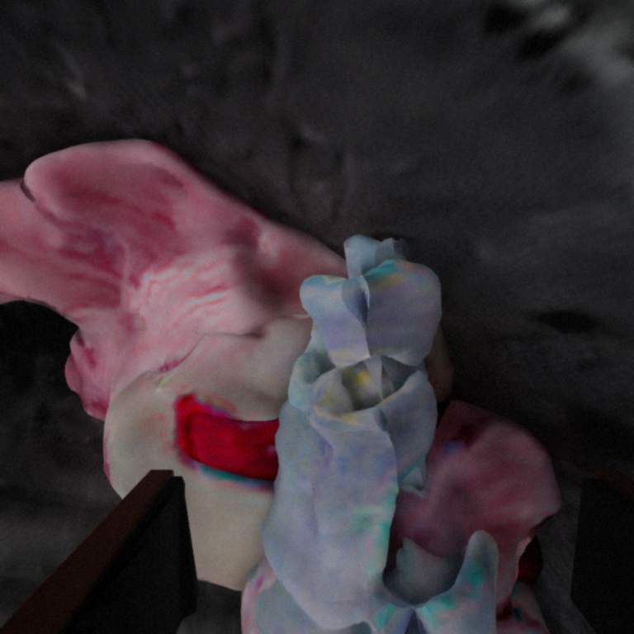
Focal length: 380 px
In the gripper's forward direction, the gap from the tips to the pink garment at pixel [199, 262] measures 73 millimetres.
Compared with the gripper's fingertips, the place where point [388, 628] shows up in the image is lower.
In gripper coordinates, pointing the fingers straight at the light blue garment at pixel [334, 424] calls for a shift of 8 millimetres left and 14 millimetres up.
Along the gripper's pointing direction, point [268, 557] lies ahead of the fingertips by 32 millimetres.
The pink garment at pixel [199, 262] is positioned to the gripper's left.
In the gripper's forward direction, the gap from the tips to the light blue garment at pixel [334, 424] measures 20 millimetres.
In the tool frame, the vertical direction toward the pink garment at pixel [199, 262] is up.
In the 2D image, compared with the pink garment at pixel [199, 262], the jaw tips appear lower.
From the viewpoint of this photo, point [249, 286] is 137 millimetres away.
